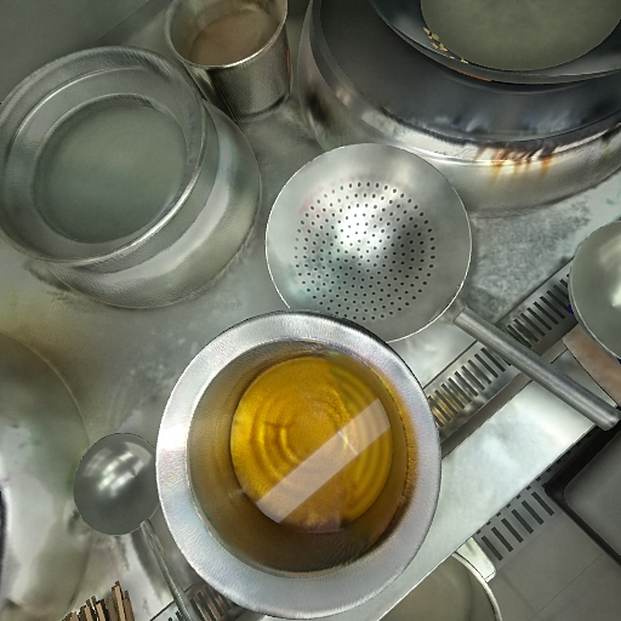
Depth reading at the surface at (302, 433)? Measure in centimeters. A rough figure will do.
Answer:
49 cm
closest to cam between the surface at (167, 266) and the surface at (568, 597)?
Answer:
the surface at (167, 266)
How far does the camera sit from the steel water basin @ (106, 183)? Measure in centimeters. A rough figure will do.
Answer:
56 cm
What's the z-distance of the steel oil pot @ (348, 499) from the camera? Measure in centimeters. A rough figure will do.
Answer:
46 cm
